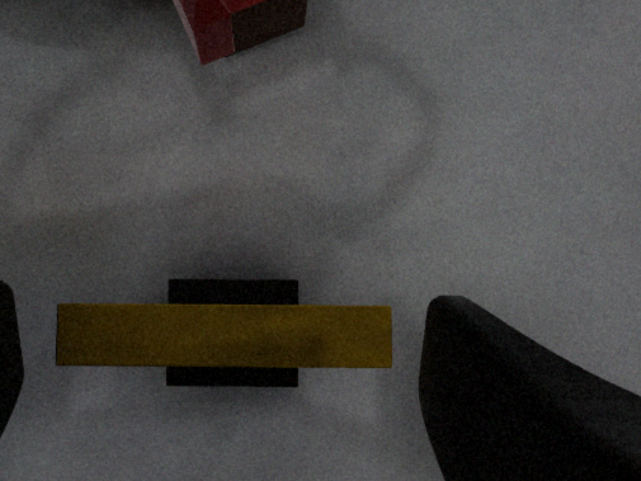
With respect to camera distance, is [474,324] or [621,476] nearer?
[621,476]

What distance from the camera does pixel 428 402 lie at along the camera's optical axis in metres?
0.12

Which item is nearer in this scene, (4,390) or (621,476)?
(621,476)

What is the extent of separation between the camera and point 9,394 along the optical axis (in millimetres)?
113

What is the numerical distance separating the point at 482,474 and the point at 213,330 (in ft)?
0.15

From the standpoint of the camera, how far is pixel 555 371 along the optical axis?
0.288 ft

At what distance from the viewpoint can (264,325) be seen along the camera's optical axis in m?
0.11

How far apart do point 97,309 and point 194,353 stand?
0.057 feet

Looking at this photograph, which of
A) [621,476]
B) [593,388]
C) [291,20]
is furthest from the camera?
[291,20]

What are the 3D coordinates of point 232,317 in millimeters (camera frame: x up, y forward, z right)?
(-12, 107, -14)

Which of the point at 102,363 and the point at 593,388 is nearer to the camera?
the point at 593,388

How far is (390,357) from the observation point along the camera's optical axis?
0.11 m

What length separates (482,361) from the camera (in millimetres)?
94

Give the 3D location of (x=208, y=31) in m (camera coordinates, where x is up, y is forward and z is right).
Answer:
(0.034, 0.109, -0.018)

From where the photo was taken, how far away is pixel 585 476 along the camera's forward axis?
0.215 ft

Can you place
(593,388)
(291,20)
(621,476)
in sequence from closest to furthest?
(621,476)
(593,388)
(291,20)

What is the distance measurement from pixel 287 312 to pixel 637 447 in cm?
5.6

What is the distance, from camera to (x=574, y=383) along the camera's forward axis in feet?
0.28

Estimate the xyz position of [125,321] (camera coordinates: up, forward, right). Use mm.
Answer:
(-13, 105, -31)

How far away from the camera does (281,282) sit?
0.14 metres

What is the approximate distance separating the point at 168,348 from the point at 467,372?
0.05m
